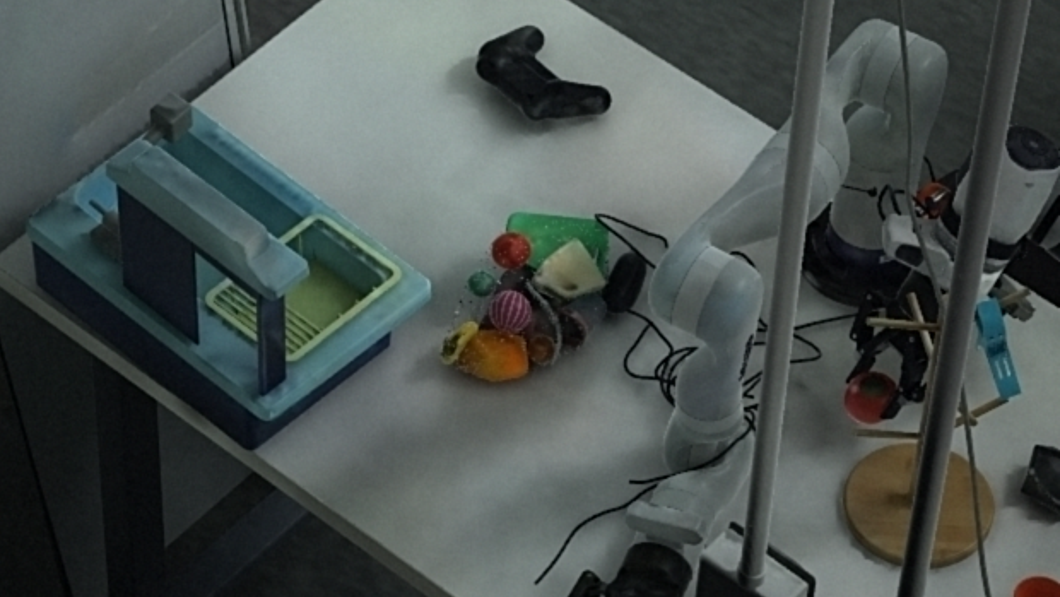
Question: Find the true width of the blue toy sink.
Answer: about 38 cm

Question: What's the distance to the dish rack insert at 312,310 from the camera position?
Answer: about 448 cm

